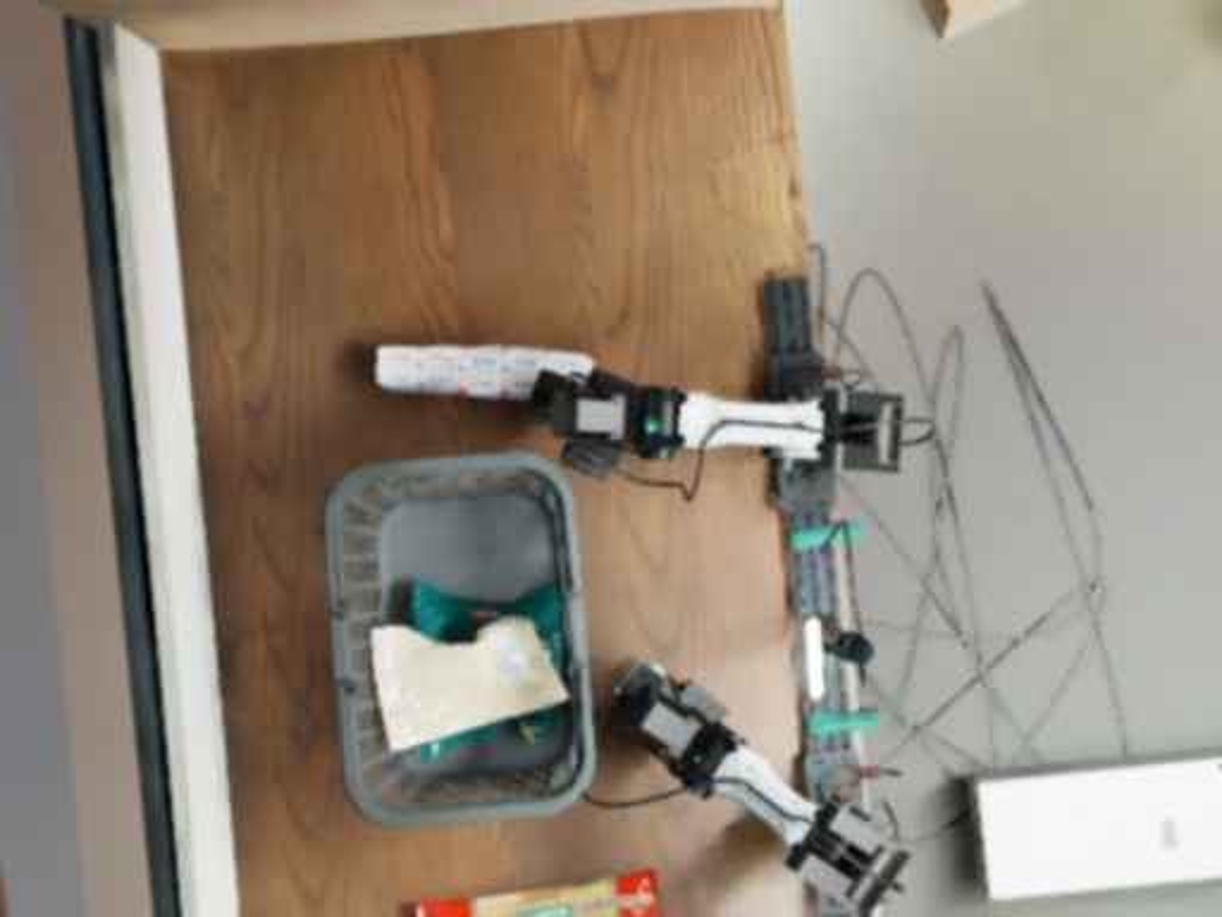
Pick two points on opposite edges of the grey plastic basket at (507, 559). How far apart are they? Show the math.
Actual span ≈ 43.8 cm
Edges: (443, 456), (473, 823)
Apparent span = √((473 − 443)² + (823 − 456)²) = 368 px
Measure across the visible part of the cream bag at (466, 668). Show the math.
Actual span ≈ 21.1 cm
Edges: (377, 691), (543, 649)
Apparent span = √((543 − 377)² + (691 − 649)²) = 171 px
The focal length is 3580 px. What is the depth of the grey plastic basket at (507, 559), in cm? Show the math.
Distance from the camera = focal length × actual span / apparent span = 3580 × 43.8 / 368 = 426.1 cm
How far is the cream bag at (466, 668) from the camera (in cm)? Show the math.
Distance from the camera = focal length × actual span / apparent span = 3580 × 21.1 / 171 = 441.7 cm
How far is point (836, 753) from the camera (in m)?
4.484
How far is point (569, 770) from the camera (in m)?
4.361
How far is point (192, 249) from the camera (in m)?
4.583
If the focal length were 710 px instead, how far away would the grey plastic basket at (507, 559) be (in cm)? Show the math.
Distance from the camera = focal length × actual span / apparent span = 710 × 43.8 / 368 = 84.5 cm
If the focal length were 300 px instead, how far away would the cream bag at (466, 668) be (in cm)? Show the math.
Distance from the camera = focal length × actual span / apparent span = 300 × 21.1 / 171 = 37.0 cm
